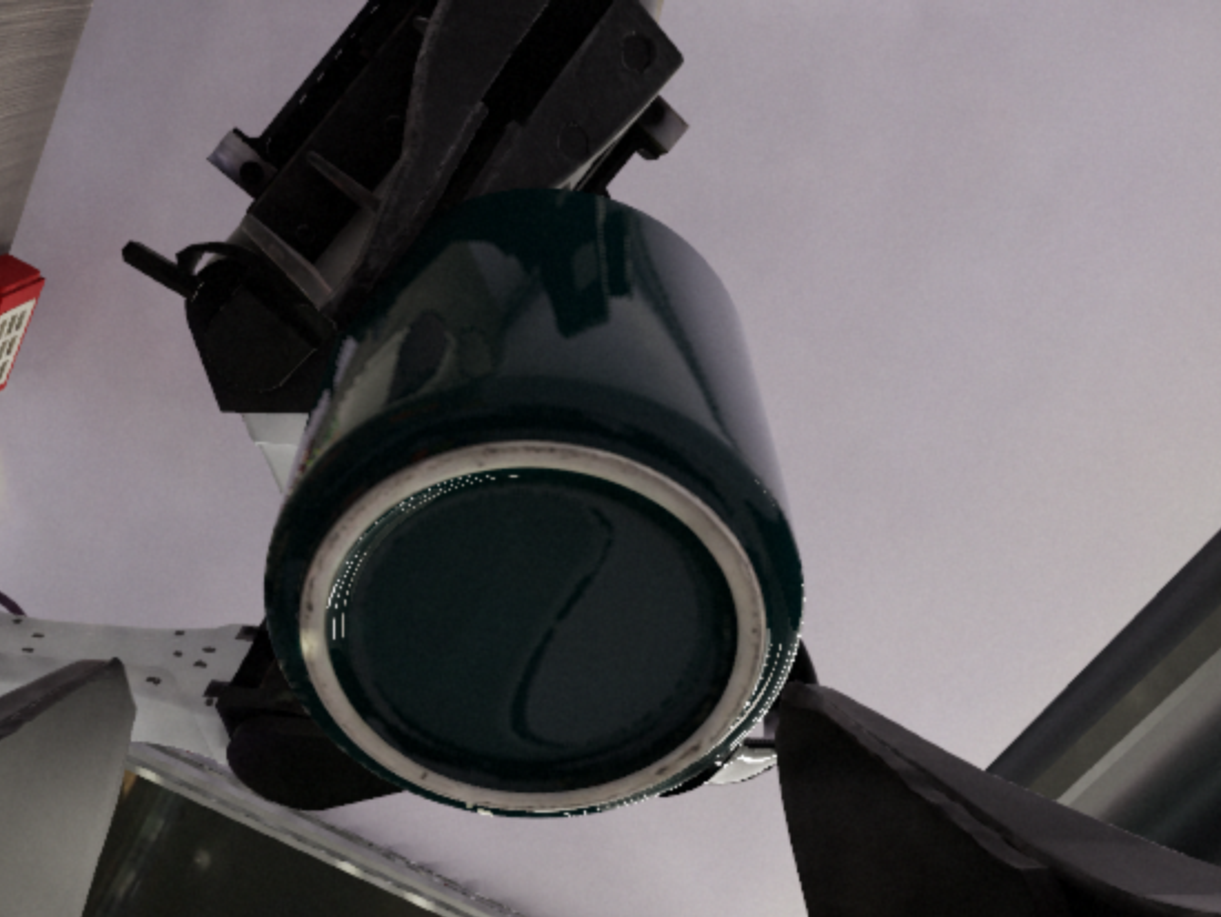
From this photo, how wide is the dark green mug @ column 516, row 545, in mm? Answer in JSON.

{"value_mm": 76}

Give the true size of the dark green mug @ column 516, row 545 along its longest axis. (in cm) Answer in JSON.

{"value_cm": 11}

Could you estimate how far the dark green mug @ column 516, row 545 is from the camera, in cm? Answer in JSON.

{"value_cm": 16}

